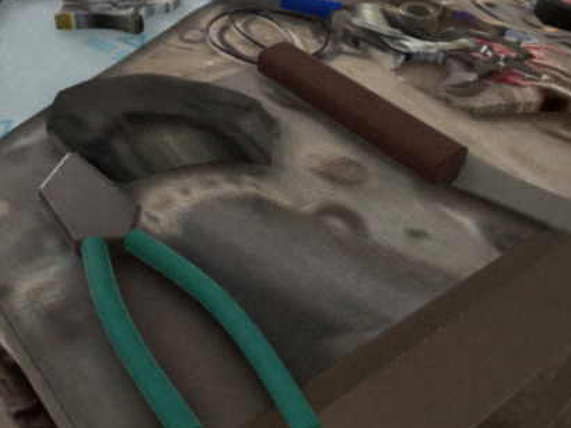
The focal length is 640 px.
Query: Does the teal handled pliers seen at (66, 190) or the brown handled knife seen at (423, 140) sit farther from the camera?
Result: I think the brown handled knife.
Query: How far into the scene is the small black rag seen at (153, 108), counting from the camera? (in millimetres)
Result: The depth is 306 mm.
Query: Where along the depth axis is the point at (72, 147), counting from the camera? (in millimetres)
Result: The depth is 292 mm.
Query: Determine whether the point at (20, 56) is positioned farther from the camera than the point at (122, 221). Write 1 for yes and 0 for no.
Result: 1
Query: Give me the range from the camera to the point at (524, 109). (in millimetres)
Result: The camera is 362 mm from the point at (524, 109).
